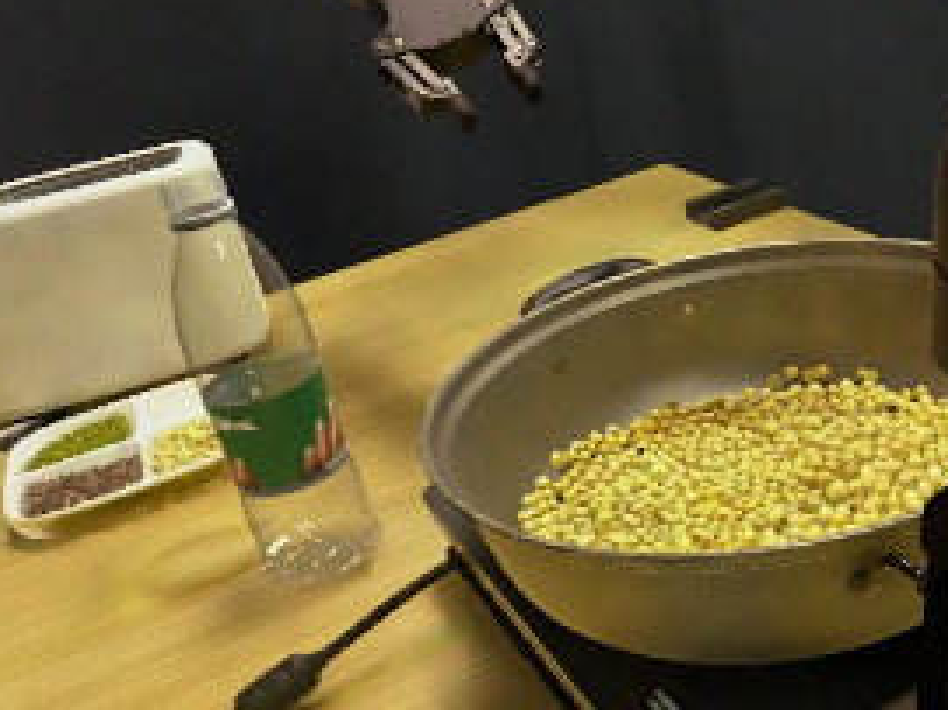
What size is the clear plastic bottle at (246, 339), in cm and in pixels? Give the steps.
Real size: about 22.6 cm
Edges: (188, 175), (332, 579)
Apparent size = sqrt((332 - 188)^2 + (579 - 175)^2) = 429 px
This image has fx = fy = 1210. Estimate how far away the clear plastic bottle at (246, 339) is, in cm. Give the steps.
Distance from the camera = focal length * real size / apparent size = 1210 * 22.6 / 429 = 63.7 cm
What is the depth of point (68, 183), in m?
0.981
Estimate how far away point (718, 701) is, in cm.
44.7
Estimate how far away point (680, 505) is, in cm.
54.7
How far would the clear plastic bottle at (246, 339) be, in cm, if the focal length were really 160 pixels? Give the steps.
Distance from the camera = focal length * real size / apparent size = 160 * 22.6 / 429 = 8.4 cm
